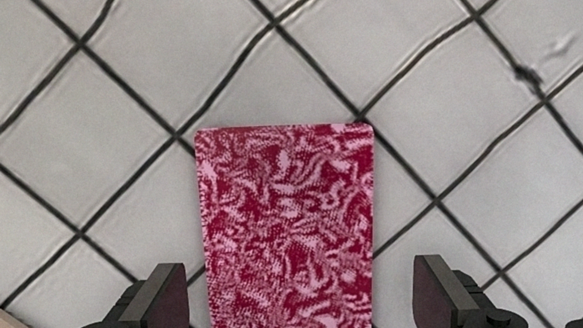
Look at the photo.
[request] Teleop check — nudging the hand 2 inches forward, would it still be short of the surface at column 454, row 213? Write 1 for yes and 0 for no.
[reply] 0
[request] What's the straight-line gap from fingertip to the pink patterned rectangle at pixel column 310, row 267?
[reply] 1.0 inches
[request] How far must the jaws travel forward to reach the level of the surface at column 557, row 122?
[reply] 1.1 inches
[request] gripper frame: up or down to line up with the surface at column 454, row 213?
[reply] up
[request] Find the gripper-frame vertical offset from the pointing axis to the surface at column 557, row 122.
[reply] up 1.8 inches
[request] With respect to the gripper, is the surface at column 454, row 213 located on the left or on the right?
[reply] right
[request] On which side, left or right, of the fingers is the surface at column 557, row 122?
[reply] right
